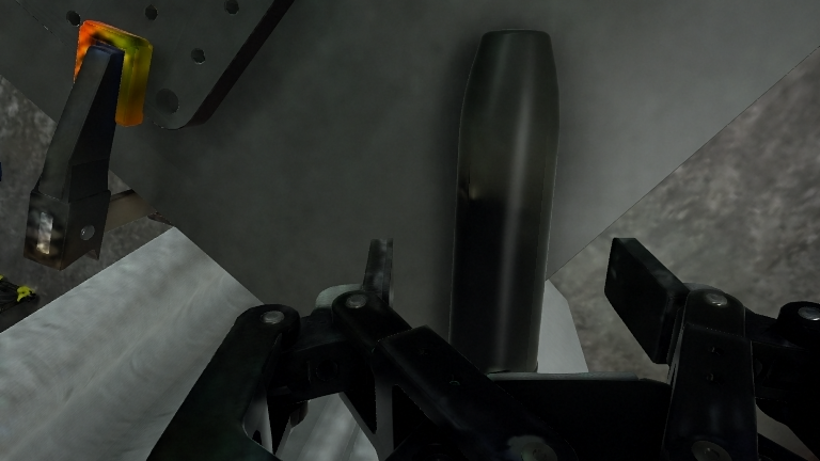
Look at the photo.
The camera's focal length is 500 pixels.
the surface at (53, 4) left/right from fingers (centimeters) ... left 17.9
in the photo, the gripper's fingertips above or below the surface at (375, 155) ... below
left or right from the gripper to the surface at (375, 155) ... left
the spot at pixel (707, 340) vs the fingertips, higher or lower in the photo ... lower
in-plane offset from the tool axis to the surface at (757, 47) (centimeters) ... right 10.6, up 6.5
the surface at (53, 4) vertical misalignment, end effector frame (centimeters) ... up 8.0
